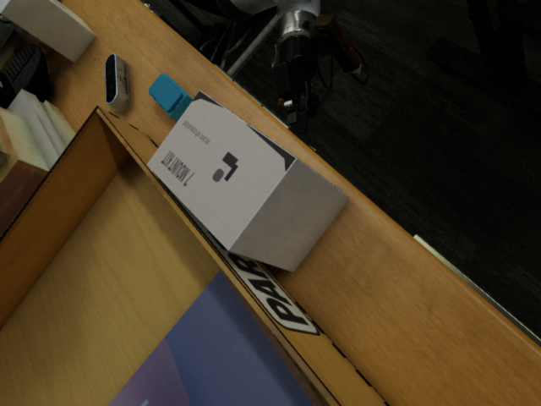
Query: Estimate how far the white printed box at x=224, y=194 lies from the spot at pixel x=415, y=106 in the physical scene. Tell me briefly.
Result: My estimate is 49.9 inches.
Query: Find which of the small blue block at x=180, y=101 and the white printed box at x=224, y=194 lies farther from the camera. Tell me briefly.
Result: It's the small blue block.
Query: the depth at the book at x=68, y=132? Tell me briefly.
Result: I'd estimate 24.1 inches.
